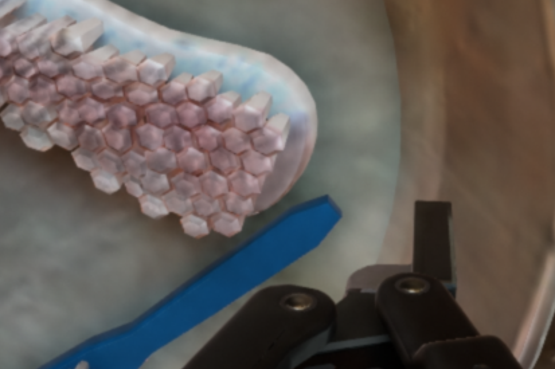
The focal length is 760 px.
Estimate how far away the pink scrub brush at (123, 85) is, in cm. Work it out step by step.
Real size ~ 4.9 cm
Opposite edges: (90, 171), (149, 20)
Size in the image = sqrt((149 - 90)**2 + (171 - 20)**2) = 162 px
Depth = focal length * real size / size in the image = 760 * 4.9 / 162 = 23.0 cm
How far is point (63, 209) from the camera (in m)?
0.26
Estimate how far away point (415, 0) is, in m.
0.23
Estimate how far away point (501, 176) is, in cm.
21.1
